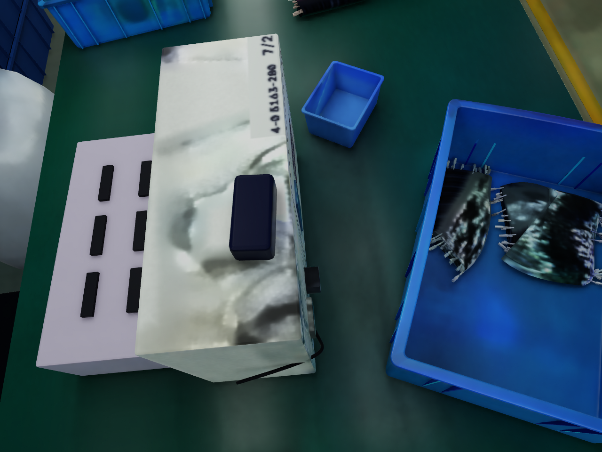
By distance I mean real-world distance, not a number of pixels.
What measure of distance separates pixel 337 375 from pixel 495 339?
263 millimetres

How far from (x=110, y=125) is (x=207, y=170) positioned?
570 mm

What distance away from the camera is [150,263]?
0.471 m

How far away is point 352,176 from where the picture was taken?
85.1 centimetres

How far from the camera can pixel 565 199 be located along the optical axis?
764 millimetres

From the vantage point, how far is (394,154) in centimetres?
86.6

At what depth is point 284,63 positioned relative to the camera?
1.001 m

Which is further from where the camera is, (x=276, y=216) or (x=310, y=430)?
(x=310, y=430)

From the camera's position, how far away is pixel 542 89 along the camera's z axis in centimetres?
90.6

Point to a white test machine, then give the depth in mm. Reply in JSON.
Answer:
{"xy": [151, 190], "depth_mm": 513}

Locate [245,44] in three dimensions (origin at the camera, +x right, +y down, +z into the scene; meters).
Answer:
(-0.080, -0.263, 0.608)

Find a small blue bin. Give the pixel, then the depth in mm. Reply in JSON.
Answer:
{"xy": [326, 107], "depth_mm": 922}

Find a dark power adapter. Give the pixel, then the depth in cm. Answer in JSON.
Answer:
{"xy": [259, 242], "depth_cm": 43.9}

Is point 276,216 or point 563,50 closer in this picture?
point 276,216

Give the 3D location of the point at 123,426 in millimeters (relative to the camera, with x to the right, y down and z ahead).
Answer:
(-288, 326, 684)

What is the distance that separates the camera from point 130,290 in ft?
2.095

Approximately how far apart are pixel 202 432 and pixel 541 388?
21.06 inches

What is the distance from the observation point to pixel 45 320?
0.635 metres

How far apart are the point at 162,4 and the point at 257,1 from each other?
24.2 cm

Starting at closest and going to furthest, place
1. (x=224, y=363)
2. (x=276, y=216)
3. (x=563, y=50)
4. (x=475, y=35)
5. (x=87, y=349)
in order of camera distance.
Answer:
(x=276, y=216), (x=224, y=363), (x=87, y=349), (x=475, y=35), (x=563, y=50)
